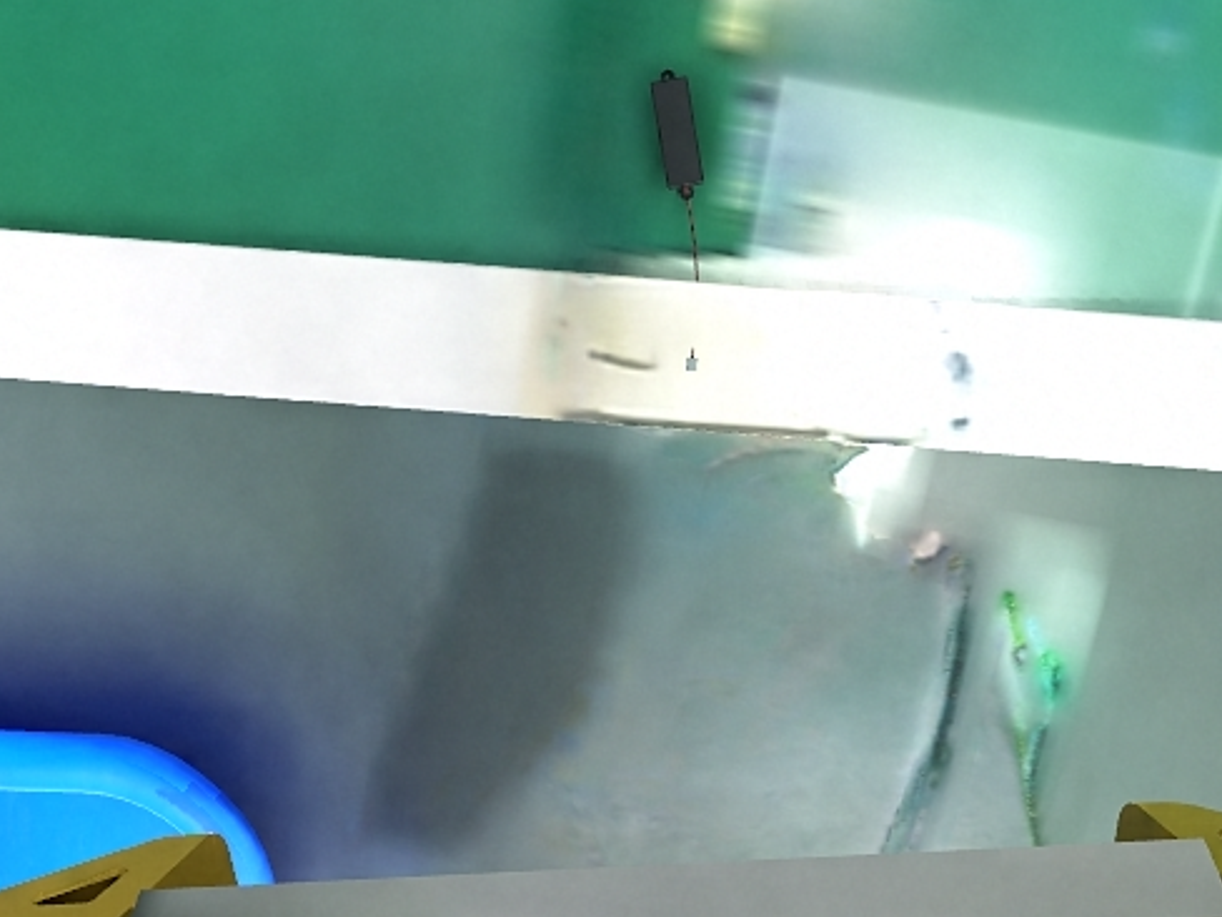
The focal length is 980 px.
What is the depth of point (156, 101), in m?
0.254
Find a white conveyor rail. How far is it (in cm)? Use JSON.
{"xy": [840, 374], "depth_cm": 25.6}
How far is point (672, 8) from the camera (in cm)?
24.7
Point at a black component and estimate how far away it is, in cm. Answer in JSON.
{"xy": [677, 121], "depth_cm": 24.3}
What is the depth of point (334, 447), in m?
0.265
